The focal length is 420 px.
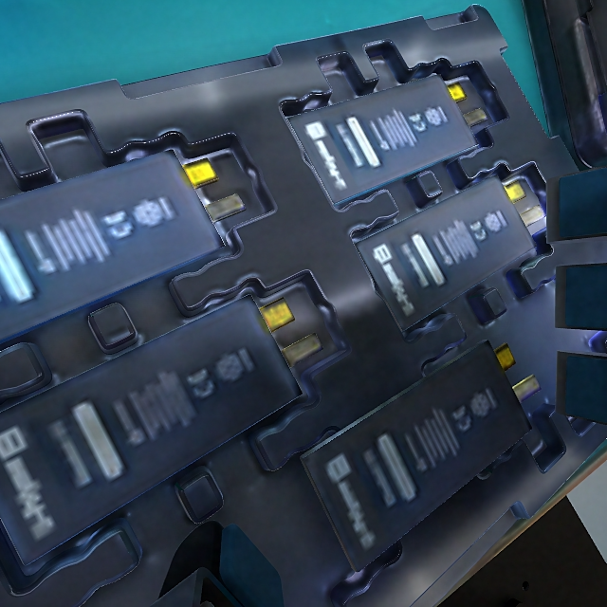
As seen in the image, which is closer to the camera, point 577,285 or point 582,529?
point 577,285

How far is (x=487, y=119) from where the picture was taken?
227 mm

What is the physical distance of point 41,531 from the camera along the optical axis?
123mm

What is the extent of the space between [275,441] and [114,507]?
0.05 metres

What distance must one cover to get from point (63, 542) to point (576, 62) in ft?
1.14

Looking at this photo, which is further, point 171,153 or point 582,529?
point 582,529

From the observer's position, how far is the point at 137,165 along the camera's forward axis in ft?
0.51

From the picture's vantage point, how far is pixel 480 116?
226 mm

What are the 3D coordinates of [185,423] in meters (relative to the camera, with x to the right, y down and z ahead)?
(-0.040, 0.040, 0.142)

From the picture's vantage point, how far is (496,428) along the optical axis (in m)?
0.17

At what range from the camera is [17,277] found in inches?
5.26

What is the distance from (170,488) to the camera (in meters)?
0.14

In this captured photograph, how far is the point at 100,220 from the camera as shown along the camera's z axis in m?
0.15

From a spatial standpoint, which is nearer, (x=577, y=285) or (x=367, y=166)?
(x=577, y=285)

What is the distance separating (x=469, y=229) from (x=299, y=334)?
0.10 m

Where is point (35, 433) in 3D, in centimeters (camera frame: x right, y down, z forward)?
(-8.0, 3.9, 12.7)

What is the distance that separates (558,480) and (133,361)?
0.18m
